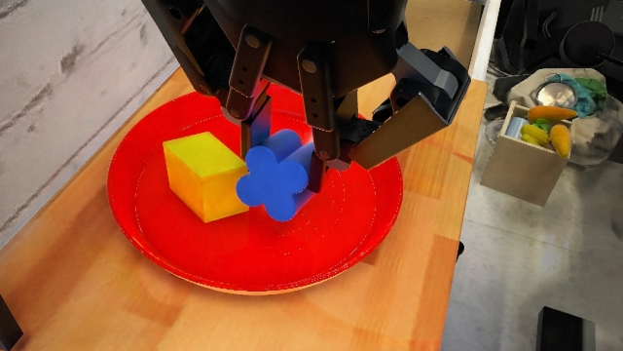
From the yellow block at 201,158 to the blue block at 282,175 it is 2.4 inches.
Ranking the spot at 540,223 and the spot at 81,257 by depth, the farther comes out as the spot at 540,223.
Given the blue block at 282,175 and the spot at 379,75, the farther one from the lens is the blue block at 282,175.
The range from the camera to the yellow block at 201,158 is 12.7 inches.
